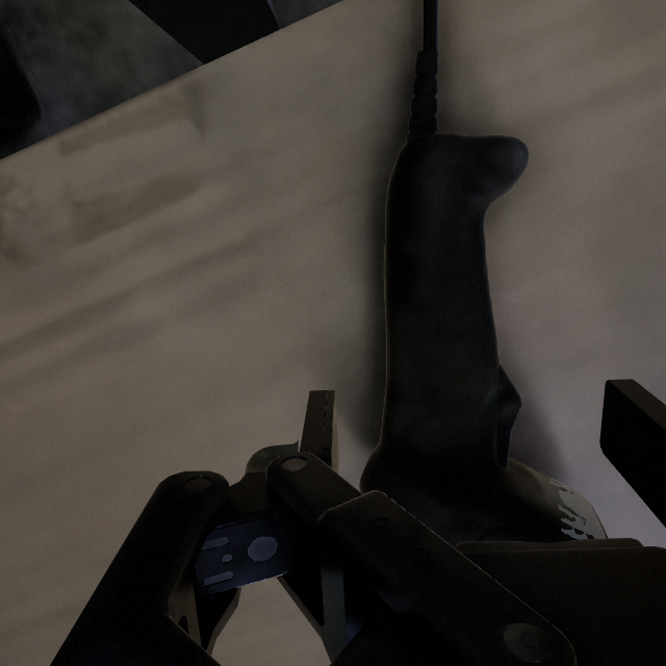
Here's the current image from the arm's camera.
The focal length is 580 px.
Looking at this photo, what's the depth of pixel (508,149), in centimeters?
19 cm
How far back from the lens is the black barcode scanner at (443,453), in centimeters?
20 cm
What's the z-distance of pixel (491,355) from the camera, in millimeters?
206 mm
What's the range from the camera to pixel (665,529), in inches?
10 in
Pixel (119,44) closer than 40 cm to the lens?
no
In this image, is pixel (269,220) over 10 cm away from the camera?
yes
